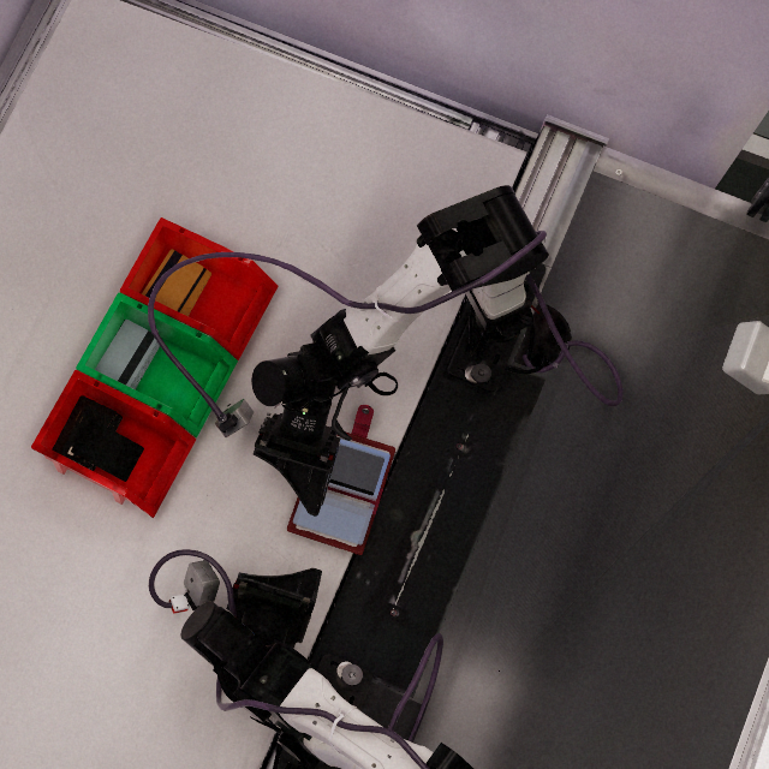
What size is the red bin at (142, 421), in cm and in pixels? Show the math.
Physical size: about 18.8 cm
Opposite edges: (50, 411), (176, 476)
Size in the image = sqrt((176 - 50)^2 + (476 - 411)^2) = 142 px
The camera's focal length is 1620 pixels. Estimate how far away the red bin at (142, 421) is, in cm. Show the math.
Distance = focal length * physical size / size in the image = 1620 * 18.8 / 142 = 214.5 cm
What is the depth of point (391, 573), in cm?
212.7
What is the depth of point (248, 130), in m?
2.314
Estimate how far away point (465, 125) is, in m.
2.331
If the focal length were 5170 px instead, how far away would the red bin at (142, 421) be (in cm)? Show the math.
Distance = focal length * physical size / size in the image = 5170 * 18.8 / 142 = 684.5 cm
